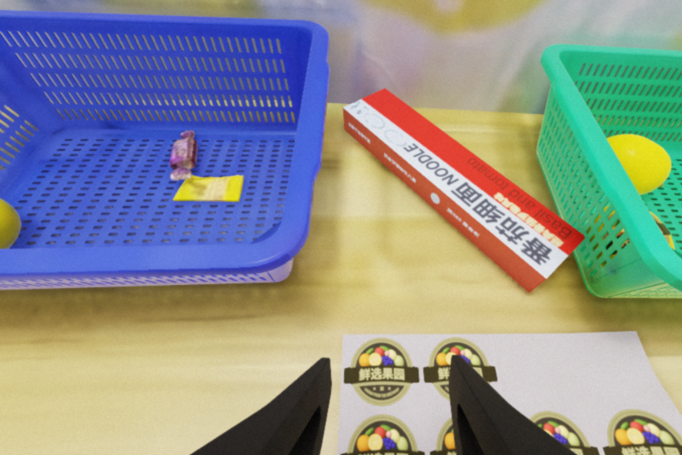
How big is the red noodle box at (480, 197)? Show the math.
Real size ≈ 27.3 cm
Edge pixels: (366, 96), (558, 266)
Apparent size = √((558 − 366)² + (266 − 96)²) = 256 px
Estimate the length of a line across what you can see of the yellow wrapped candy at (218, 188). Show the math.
Real size ≈ 6.0 cm
Edge pixels: (179, 188), (242, 188)
Apparent size = 242 − 179 = 63 px
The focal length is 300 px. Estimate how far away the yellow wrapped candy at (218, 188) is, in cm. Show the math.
Distance = focal length × real size ÷ apparent size = 300 × 6.0 ÷ 63 = 28.6 cm
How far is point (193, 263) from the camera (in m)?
0.155
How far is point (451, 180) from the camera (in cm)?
29.8
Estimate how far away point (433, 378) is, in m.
0.231
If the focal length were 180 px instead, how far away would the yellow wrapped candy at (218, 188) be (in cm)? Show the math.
Distance = focal length × real size ÷ apparent size = 180 × 6.0 ÷ 63 = 17.1 cm
